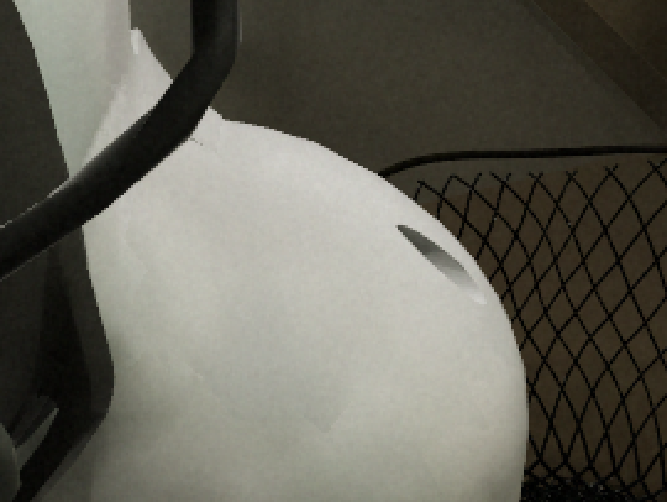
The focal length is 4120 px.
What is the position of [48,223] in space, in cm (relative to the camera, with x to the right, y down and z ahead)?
(-2.8, -0.3, 41.3)

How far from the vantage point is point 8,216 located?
491mm

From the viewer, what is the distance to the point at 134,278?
0.547m

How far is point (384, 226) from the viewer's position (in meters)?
0.578

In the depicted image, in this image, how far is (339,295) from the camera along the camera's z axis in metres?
0.562

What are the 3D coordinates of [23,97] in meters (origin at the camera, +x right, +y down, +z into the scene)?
(-0.037, -0.018, 0.494)

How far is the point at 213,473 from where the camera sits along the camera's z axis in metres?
0.548

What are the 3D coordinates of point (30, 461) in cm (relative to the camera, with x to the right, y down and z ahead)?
(-3.8, 2.6, 51.8)

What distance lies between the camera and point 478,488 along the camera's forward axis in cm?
56.9

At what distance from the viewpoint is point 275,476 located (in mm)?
550

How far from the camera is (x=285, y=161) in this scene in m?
0.582

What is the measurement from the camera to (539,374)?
1329mm
